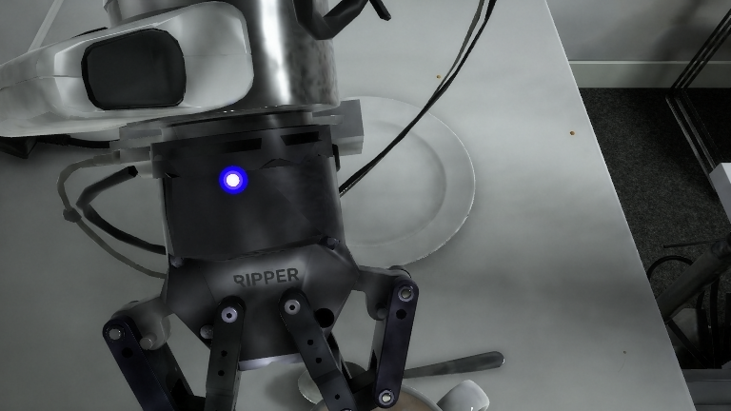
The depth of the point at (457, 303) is 41.8 centimeters.
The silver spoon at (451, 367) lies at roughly 38.6 centimeters from the camera.
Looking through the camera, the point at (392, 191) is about 47.4 centimeters away.
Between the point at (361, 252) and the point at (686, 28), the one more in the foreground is the point at (361, 252).
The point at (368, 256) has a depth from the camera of 42.3 centimeters.
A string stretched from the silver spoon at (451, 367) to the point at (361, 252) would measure 10.9 centimeters.
